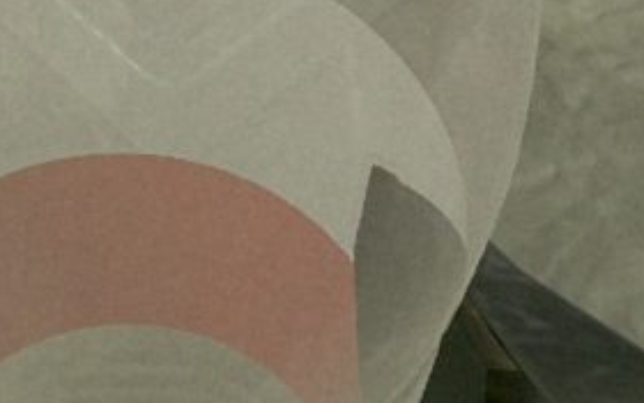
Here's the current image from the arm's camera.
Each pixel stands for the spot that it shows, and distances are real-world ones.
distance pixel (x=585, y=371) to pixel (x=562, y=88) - 208 mm
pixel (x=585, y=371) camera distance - 95 mm
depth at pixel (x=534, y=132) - 290 mm
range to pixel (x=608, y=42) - 304 mm
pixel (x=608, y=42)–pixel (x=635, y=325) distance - 69 mm
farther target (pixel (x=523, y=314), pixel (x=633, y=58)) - Pixel (x=633, y=58)
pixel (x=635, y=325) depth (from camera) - 268 mm
